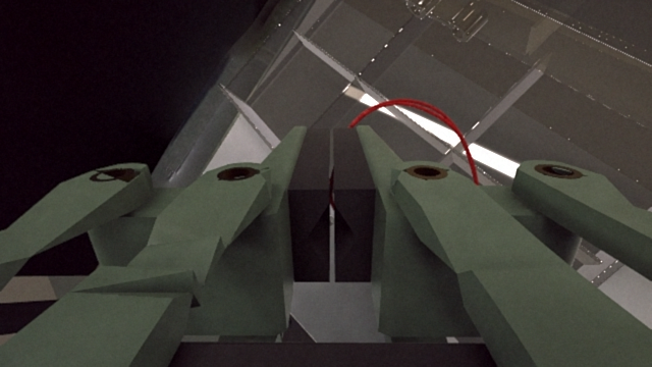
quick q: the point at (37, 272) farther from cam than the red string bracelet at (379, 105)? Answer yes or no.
Yes
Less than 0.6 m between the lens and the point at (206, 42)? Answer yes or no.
No
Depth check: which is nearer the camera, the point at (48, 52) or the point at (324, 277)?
point at (324, 277)
